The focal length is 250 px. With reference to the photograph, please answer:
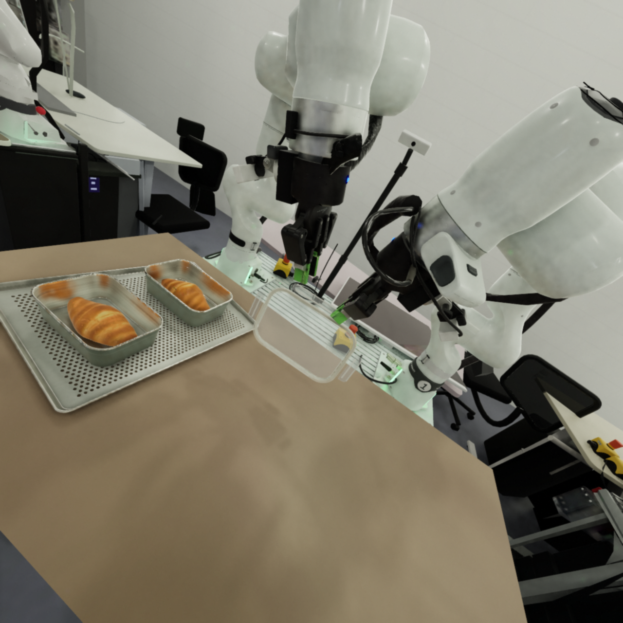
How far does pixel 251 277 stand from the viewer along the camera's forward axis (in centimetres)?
104.3

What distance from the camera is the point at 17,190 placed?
1.146m

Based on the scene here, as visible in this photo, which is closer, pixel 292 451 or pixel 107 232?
pixel 292 451

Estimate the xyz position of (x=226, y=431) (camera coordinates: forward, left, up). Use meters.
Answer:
(0.449, 0.151, -0.215)

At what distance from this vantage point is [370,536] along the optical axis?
16.73 inches

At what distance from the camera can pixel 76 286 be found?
0.486 m

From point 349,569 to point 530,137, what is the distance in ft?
1.884

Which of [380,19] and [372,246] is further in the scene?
[372,246]

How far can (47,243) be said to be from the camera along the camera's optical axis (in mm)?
1368

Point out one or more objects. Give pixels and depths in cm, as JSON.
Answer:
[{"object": "brown bread", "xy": [112, 324], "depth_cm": 45.5}, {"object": "clear container lid", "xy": [317, 351], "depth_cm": 47.9}, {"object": "silver perforated tray", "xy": [35, 349], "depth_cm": 41.1}, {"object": "silver metal container", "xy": [209, 289], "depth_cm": 67.1}]

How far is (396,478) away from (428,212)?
0.528 metres

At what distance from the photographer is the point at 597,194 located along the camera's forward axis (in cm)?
37.2

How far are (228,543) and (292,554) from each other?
0.095 metres

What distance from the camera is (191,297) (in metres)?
0.601

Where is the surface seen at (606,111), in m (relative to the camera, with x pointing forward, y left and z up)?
(0.188, -0.220, 0.149)

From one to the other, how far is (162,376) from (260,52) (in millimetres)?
725

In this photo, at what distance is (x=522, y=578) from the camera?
4.097ft

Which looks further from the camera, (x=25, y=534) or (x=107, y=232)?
(x=107, y=232)
